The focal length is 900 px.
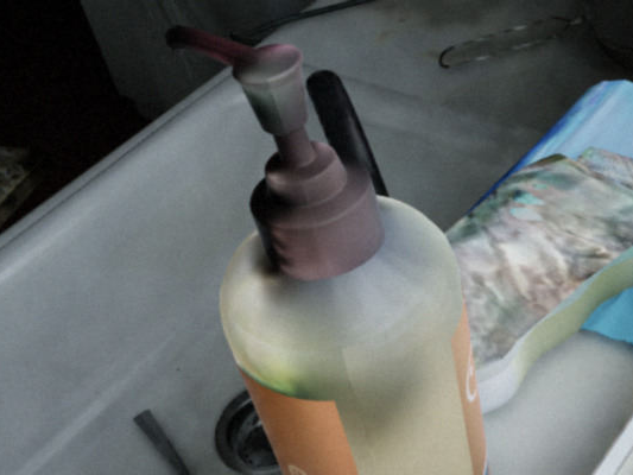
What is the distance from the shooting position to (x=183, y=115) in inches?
38.44

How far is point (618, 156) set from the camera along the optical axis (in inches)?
14.50

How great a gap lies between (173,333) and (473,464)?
779mm

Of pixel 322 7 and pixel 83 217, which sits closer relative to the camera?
pixel 83 217

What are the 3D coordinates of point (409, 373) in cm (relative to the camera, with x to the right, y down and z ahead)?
(2.2, 3.3, 21.5)

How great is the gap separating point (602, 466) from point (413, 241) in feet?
0.271

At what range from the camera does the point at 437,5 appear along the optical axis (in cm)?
107.5

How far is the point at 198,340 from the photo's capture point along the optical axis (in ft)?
3.317

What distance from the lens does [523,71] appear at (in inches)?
36.95

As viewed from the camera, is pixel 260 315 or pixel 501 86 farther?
pixel 501 86

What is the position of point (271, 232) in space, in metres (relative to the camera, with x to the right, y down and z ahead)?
(-0.010, -0.001, 0.206)

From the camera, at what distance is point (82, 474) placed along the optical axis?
91.0 centimetres

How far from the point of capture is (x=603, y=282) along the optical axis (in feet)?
1.118

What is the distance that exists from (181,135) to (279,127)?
2.572 ft

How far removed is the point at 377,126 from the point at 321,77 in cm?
22.0

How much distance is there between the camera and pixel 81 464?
919 mm

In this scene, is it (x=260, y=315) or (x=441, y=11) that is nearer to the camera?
(x=260, y=315)
